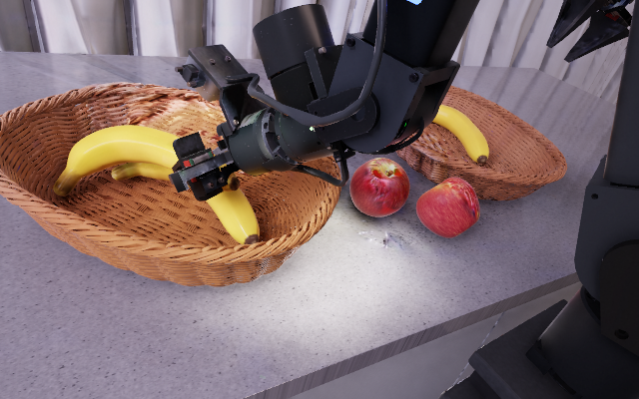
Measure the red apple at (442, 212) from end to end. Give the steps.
True size: about 7.4 cm
Edge pixels: (424, 225), (475, 191)
Apparent size = sqrt((475 - 424)^2 + (225 - 191)^2) = 61 px
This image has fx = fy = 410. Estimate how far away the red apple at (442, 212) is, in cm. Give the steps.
Distance from the camera = focal length * true size / apparent size = 410 * 7.4 / 61 = 49.7 cm
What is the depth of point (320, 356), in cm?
35.5
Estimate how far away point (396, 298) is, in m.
0.43
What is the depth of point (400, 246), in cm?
49.8
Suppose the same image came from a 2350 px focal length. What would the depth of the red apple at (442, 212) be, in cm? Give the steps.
Distance from the camera = focal length * true size / apparent size = 2350 * 7.4 / 61 = 285.1 cm
